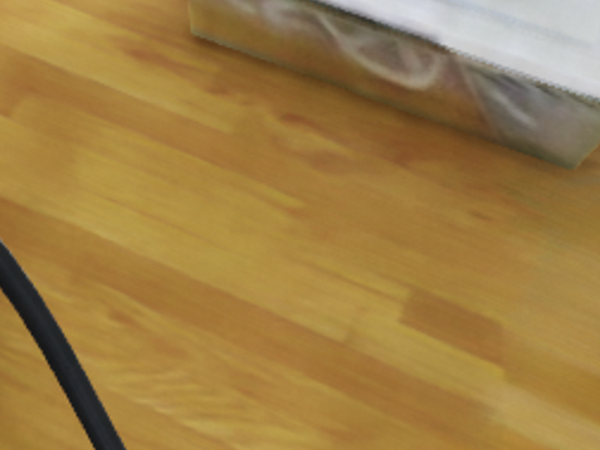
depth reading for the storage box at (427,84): 1.43 m.
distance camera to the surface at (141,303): 1.18 m.
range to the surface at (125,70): 1.43 m.
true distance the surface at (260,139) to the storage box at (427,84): 0.21 m.
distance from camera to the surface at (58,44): 1.44 m.
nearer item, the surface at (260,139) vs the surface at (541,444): The surface at (541,444).
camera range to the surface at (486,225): 1.37 m.
